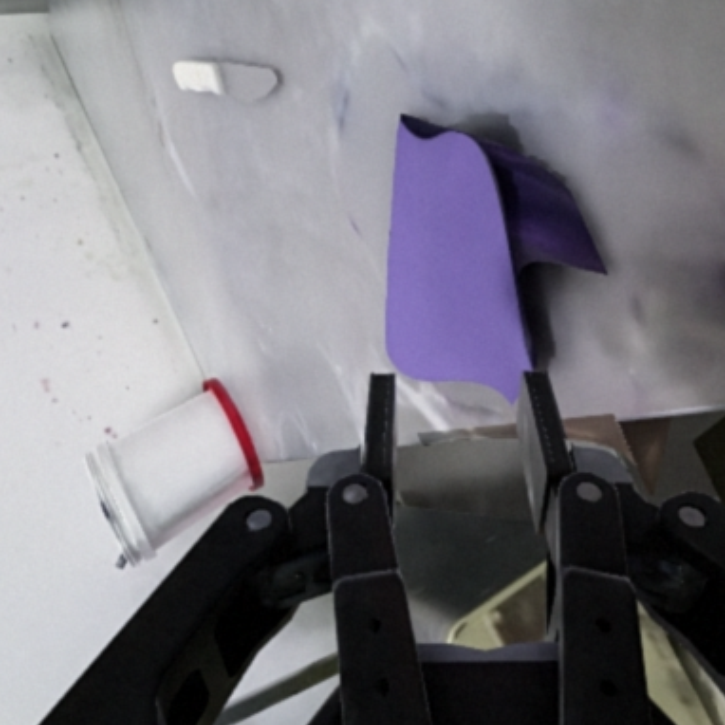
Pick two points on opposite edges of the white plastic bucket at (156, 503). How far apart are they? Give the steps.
Actual size ≈ 15.7 cm
Edge pixels: (145, 423), (193, 525)
Size in the image = √((193 - 145)² + (525 - 423)²) = 113 px
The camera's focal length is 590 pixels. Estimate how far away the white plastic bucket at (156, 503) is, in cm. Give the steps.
Depth = focal length × actual size / size in the image = 590 × 15.7 / 113 = 82.0 cm
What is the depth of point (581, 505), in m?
0.115
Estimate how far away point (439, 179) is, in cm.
19.2
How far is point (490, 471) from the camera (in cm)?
75.1
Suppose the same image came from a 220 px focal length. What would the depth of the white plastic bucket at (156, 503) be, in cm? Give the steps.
Depth = focal length × actual size / size in the image = 220 × 15.7 / 113 = 30.6 cm
